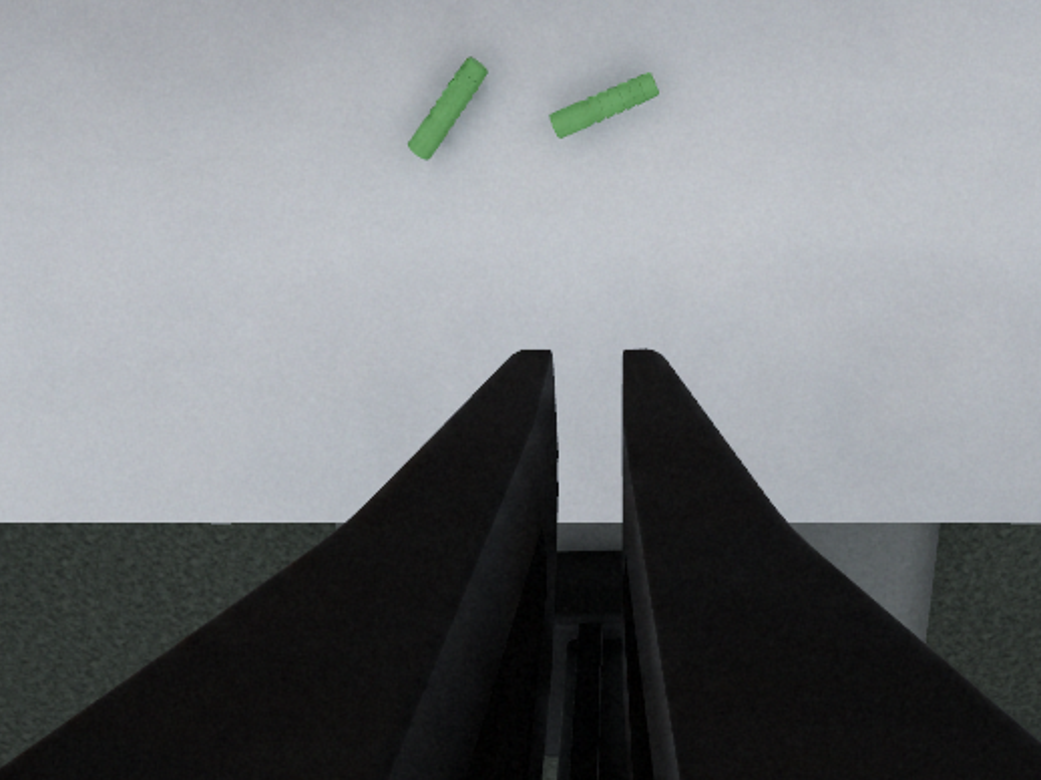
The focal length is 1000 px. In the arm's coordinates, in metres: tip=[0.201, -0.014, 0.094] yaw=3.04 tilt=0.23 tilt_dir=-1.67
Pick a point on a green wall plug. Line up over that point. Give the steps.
Green wall plug: at (443, 107)
Going straight down, the gripper lands at: (609, 100)
Offset right in the picture ≈ -0.037 m
Offset up in the picture ≈ -0.002 m
Picture right, in the arm's axes = (cos(yaw), sin(yaw)) = (cos(3.04), sin(3.04)) = (-0.995, 0.101)
Picture up, in the arm's axes = (-sin(yaw), cos(yaw)) = (-0.101, -0.995)
Move = offset right × picture right + offset up × picture up = -0.037 × (-0.995, 0.101) + (-0.002) × (-0.101, -0.995) = (0.037, -0.002) m
New position = tip + move = (0.201, -0.014) + (0.037, -0.002) = (0.238, -0.016) m
Distance to move = √(0.037² + (-0.002)²) = 0.037 m
Lined up already (within 0.02 m)? 0.037 ≥ 0.02, so no
